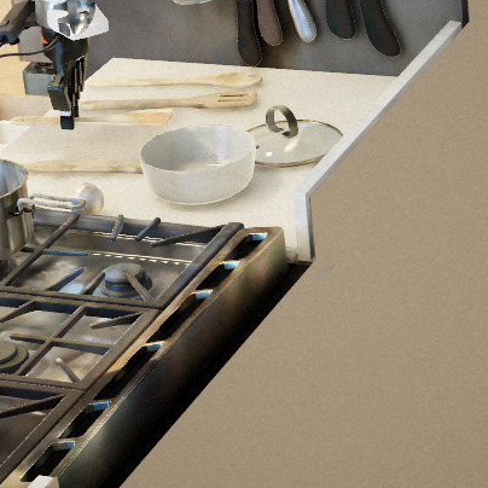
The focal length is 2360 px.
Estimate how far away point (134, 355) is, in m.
2.984
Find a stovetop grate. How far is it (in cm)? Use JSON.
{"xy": [115, 315], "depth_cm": 313.0}
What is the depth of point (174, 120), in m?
3.837
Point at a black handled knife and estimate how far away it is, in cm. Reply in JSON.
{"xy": [387, 45], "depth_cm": 388.0}
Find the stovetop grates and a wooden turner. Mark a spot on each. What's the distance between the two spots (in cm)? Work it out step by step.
Stovetop grates: pixel (82, 220), depth ~ 341.3 cm
Wooden turner: pixel (164, 115), depth ~ 372.3 cm
Gap across the image ~ 19.4 cm
Depth gap = 372.3 - 341.3 = 31.0 cm
Total distance = sqrt(gap across the image**2 + depth gap**2) = sqrt(19.4**2 + 31.0**2) = 36.6 cm
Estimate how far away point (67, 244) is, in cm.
342.5
